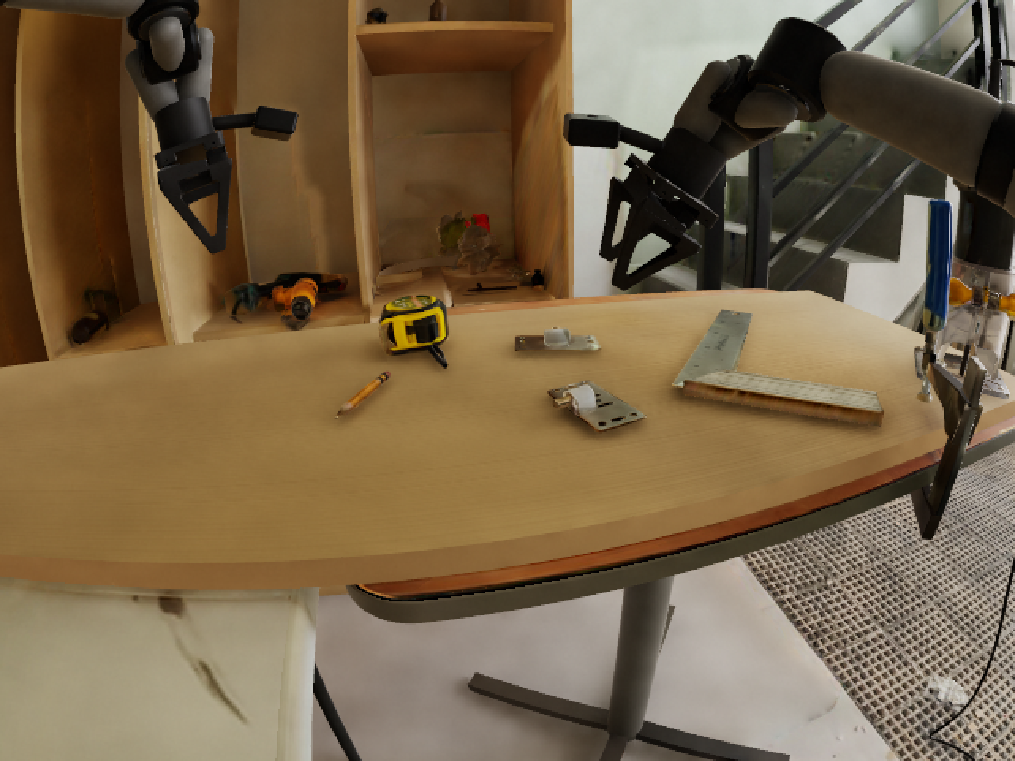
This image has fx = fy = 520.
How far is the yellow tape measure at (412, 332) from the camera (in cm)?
49.0
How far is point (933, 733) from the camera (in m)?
0.612
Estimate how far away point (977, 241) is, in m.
0.336
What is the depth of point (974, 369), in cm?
25.2
